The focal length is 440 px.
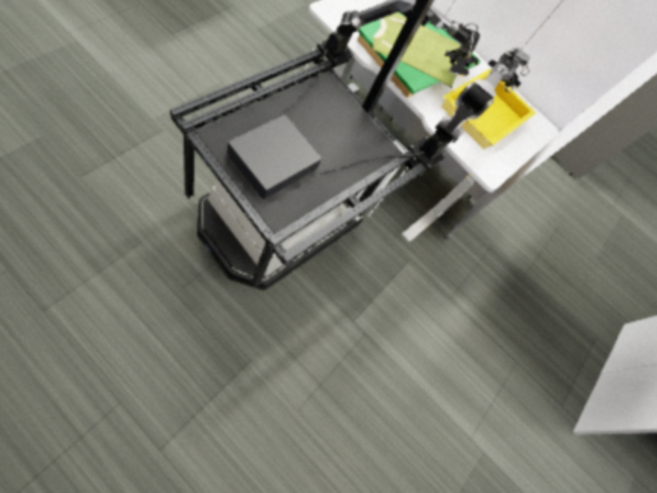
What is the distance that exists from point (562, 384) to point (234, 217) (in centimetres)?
193.9

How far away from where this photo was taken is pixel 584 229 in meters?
2.944

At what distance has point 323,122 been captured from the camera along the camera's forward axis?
68.87 inches

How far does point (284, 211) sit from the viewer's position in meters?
1.542

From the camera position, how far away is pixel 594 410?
2.338m

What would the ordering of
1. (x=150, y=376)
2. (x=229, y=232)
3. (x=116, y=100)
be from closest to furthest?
(x=150, y=376) < (x=229, y=232) < (x=116, y=100)

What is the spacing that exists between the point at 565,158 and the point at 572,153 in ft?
0.207

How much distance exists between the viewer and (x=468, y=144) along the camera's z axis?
1.905 meters

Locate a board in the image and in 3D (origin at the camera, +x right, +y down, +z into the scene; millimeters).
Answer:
(407,82), at (333, -703, 1848)

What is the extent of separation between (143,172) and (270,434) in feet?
4.694

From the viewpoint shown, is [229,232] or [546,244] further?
[546,244]

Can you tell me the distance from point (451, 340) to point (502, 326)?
0.341 meters

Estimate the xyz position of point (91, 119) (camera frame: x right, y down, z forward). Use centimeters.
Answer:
(-127.6, -68.7, 227.0)

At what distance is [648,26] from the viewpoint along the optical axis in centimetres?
165.4

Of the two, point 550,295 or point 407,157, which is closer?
point 407,157

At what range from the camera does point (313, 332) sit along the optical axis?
2.157 m

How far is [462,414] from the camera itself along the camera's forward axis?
2.208m

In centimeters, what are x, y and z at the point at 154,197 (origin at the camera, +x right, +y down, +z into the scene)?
(-89.7, -25.2, 219.6)
